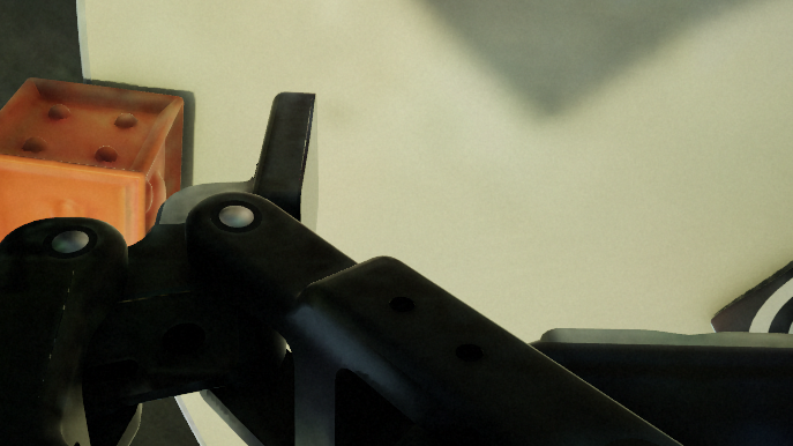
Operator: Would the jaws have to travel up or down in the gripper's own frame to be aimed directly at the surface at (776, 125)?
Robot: Down
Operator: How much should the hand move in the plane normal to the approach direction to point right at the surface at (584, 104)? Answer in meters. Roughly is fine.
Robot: 0.04 m to the right; 0.06 m down
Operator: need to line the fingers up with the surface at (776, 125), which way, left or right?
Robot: Right
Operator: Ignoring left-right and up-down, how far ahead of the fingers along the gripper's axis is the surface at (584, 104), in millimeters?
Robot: 144 mm
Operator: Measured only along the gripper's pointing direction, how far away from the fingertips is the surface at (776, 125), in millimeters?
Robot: 143 mm
